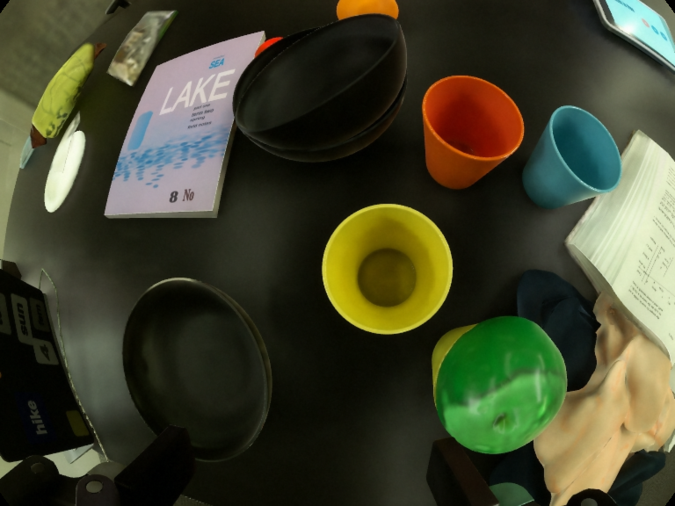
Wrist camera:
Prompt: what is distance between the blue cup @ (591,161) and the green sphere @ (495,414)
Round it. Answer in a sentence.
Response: That's roughly 24 cm.

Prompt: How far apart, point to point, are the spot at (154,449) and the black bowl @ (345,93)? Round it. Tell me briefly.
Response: Approximately 20 cm.

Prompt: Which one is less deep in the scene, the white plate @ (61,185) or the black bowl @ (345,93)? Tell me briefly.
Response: Going with the black bowl.

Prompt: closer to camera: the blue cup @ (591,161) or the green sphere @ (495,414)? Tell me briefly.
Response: Closer: the green sphere

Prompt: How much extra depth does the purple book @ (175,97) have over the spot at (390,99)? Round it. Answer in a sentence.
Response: The purple book @ (175,97) is farther by 13 cm.

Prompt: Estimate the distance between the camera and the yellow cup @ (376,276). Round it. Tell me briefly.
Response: Estimated at 24 cm.

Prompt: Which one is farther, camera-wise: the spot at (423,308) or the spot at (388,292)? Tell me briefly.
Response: Looks like the spot at (388,292).

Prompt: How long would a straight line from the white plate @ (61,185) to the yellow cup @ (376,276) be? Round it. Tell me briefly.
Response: Looks like 62 cm.

